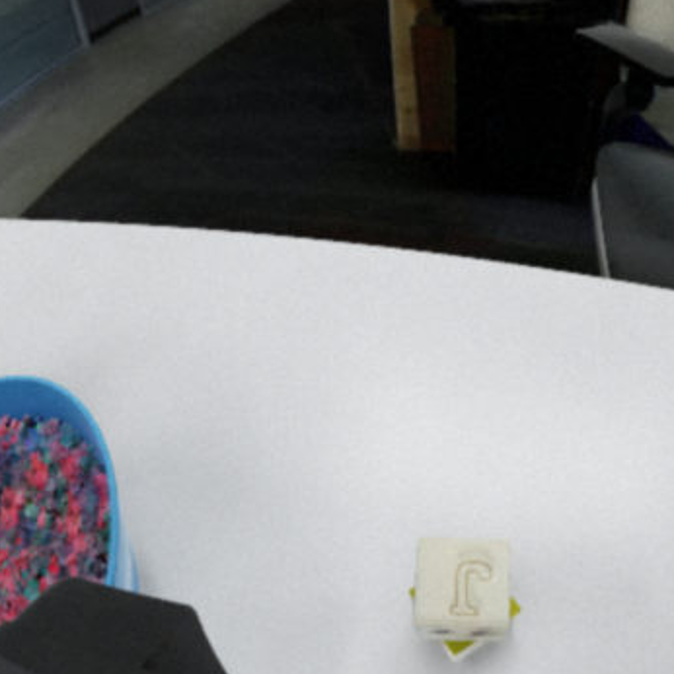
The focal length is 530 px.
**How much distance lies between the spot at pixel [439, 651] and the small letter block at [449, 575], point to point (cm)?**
6.2 centimeters

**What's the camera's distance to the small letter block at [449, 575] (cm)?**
14.8 centimeters

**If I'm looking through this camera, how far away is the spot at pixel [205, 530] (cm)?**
23.6 centimeters

